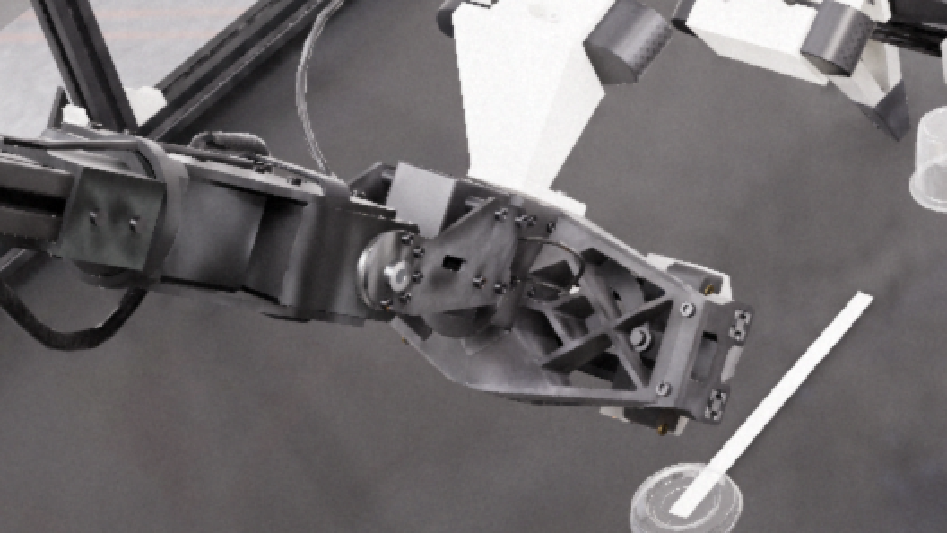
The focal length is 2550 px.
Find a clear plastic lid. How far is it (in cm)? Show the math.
Location: (668, 503)
Edges: (631, 508), (742, 508)
Span in the image = 742 - 631 = 111 px
Actual span ≈ 4.6 cm
Distance from the camera = focal length * actual span / span in the image = 2550 * 4.6 / 111 = 105.7 cm
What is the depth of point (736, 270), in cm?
117.1
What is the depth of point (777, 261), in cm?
117.0
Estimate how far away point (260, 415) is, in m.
1.15
